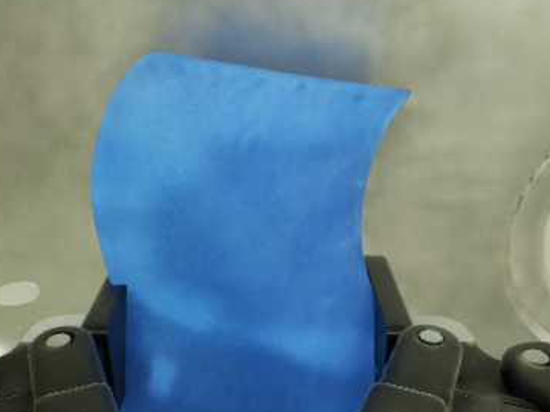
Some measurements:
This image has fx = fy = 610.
* **the surface at (431, 339) range from camera:** 11.6 cm
* **the surface at (489, 176) depth estimate:** 20.2 cm
* **the surface at (258, 32) depth estimate:** 18.2 cm
